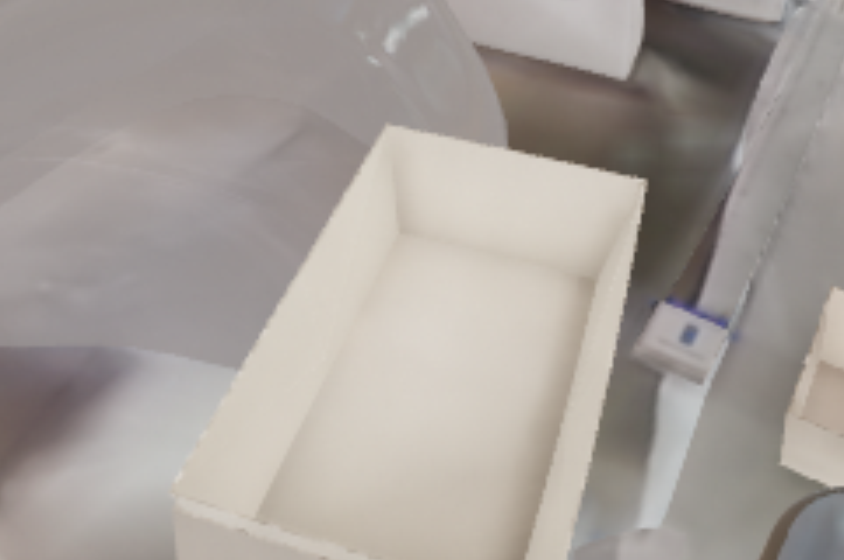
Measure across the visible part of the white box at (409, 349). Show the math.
Actual span ≈ 8.3 cm
Edges: (273, 312), (601, 402)
Apparent span = √((601 - 273)² + (402 - 312)²) = 340 px
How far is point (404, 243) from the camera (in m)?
0.305
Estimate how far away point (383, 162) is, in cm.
29.2
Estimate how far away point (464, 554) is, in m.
0.218
